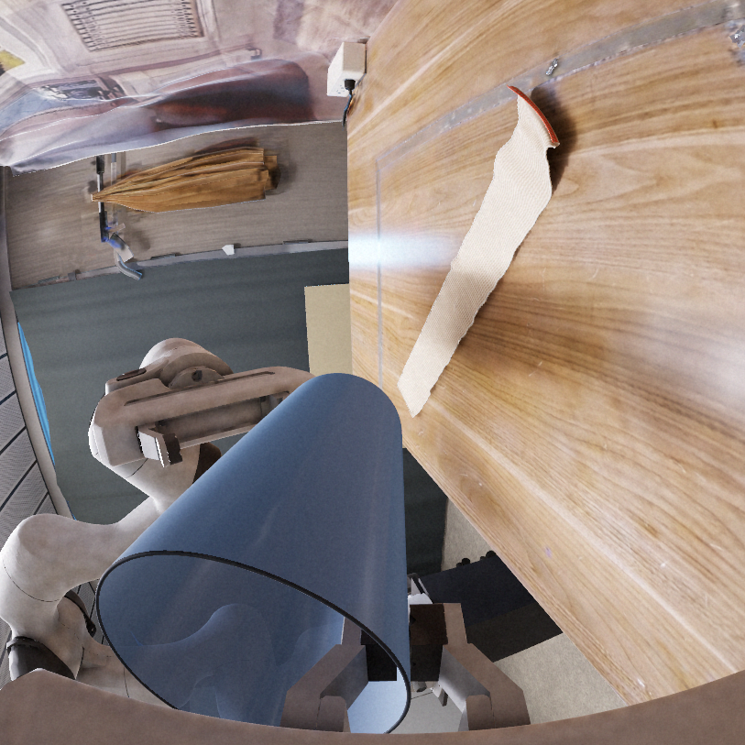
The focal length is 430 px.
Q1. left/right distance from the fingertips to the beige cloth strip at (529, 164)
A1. right: 10.7cm

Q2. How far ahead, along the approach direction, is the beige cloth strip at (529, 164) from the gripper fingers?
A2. 26.6cm

